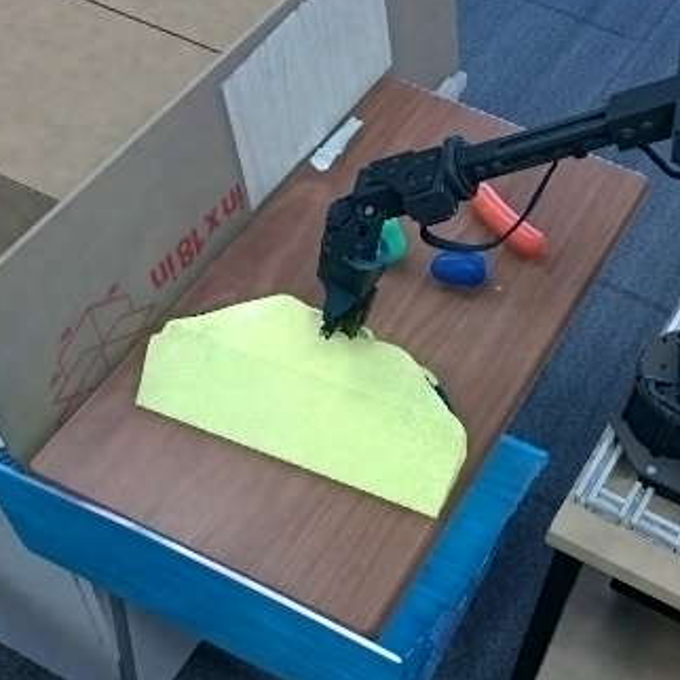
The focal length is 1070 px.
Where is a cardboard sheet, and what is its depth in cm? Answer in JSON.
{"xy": [98, 294], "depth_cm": 96.2}
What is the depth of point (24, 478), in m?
0.915
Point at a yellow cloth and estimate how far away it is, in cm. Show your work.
Position in the image: (224, 374)
Edges: (163, 331), (466, 446)
Apparent size = sqrt((466 - 163)^2 + (446 - 331)^2) = 324 px
True size: about 29.9 cm
Distance = focal length * true size / apparent size = 1070 * 29.9 / 324 = 98.7 cm
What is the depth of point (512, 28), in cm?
243.9
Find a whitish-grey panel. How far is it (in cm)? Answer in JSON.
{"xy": [300, 83], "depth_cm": 113.1}
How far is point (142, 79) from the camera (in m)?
1.029
